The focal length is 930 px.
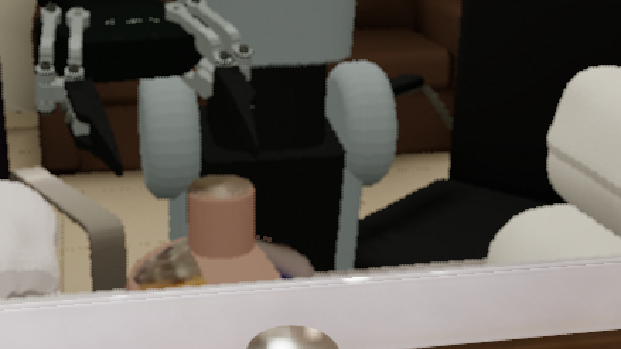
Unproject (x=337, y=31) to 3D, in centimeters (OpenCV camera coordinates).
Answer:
(0.9, -4.6, 30.2)

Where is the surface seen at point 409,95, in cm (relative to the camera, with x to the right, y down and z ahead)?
(3.3, -2.7, 31.5)

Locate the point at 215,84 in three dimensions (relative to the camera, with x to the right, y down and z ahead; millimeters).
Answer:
(-30, -29, 298)

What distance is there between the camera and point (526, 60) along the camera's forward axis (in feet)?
1.055

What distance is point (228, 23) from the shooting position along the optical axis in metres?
0.292

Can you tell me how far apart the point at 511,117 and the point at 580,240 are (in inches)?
2.35

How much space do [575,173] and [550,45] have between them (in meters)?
0.050

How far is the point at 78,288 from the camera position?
310mm

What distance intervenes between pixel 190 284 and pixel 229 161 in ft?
0.151

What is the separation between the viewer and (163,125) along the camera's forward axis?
29.8 centimetres

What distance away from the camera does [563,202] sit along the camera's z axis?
0.344m

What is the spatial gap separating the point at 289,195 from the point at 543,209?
96mm

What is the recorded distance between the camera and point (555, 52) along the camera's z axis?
1.060 feet

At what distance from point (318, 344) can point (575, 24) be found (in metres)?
0.145

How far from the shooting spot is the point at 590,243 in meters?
0.354

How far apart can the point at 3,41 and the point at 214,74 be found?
65 mm

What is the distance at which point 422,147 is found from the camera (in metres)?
0.323

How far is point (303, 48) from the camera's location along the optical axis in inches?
11.84
